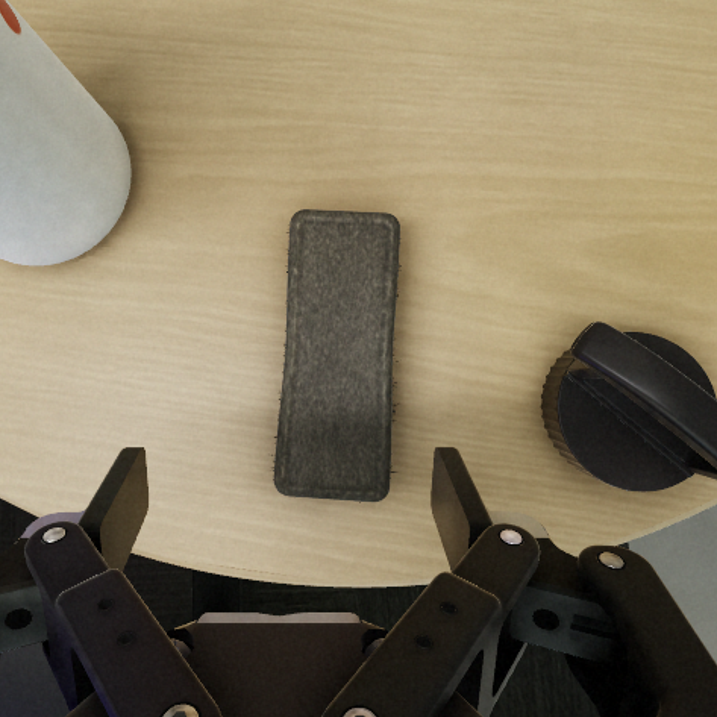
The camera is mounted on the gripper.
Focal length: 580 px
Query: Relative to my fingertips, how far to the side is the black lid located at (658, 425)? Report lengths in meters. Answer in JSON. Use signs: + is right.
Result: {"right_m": 0.154}
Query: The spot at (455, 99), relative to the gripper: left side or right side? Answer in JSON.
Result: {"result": "right"}
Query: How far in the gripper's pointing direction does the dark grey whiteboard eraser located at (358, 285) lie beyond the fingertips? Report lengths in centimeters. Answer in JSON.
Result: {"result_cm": 8.3}
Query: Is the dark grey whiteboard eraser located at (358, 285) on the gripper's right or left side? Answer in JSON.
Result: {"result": "right"}
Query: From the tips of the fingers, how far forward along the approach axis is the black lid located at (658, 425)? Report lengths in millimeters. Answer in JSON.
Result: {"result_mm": 58}
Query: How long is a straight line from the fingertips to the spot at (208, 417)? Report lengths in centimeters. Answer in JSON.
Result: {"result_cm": 10.4}
